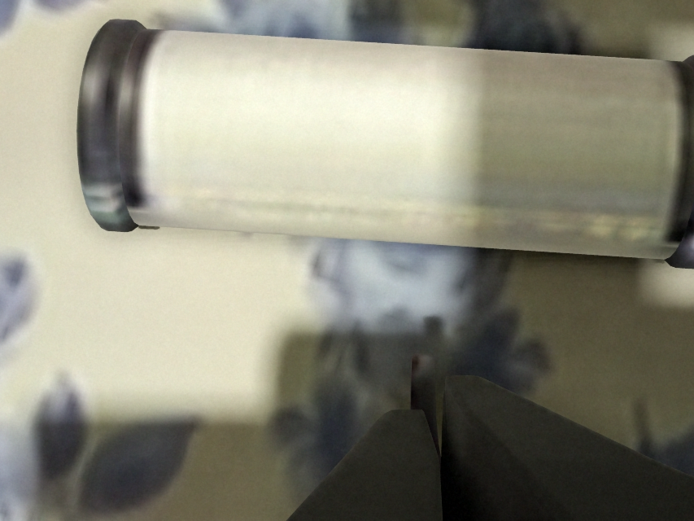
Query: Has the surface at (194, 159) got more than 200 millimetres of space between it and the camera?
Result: No.
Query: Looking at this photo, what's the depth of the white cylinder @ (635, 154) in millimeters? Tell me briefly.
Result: Approximately 88 millimetres.
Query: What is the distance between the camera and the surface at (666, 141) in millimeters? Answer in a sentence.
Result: It's roughly 87 millimetres from the lens.
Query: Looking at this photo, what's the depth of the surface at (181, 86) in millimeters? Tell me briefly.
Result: 90 millimetres from the camera.
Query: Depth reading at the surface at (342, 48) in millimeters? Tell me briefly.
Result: Estimated at 93 millimetres.
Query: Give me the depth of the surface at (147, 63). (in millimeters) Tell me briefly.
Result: Somewhere near 91 millimetres.
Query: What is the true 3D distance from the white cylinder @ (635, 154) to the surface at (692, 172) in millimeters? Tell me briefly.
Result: Just about 5 millimetres.
